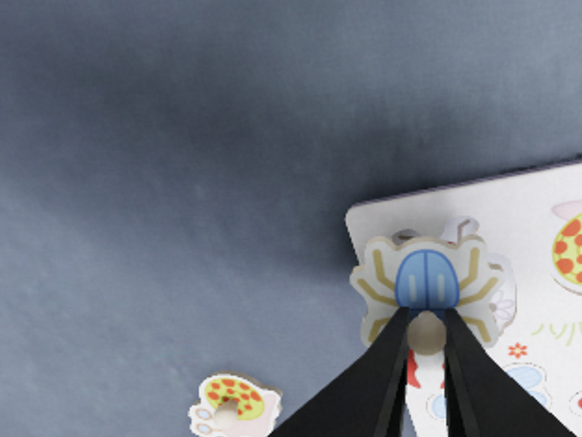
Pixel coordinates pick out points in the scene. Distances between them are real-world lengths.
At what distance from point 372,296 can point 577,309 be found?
9.0cm

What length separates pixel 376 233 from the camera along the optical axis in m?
0.134

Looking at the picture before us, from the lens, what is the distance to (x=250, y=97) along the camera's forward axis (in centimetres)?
14.3

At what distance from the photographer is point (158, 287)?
0.670 ft

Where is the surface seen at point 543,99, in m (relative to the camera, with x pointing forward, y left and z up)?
(0.096, -0.086, 0.041)

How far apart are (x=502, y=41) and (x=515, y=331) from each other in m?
0.115

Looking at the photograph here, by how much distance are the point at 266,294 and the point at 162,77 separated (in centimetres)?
9.9

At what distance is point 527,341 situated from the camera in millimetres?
123

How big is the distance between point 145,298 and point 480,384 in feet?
0.607

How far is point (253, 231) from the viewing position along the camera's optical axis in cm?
16.7

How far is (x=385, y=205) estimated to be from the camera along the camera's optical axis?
12.8 cm

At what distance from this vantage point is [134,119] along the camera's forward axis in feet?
0.551

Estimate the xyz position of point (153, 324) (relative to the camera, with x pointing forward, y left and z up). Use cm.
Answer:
(21.8, 6.2, -5.8)

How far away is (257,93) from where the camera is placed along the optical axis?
0.141 m

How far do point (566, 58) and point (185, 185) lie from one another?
0.155m

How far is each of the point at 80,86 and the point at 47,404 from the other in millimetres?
220

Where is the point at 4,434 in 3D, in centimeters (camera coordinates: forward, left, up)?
(32.5, 18.1, -15.5)

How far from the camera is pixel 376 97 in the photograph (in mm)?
122
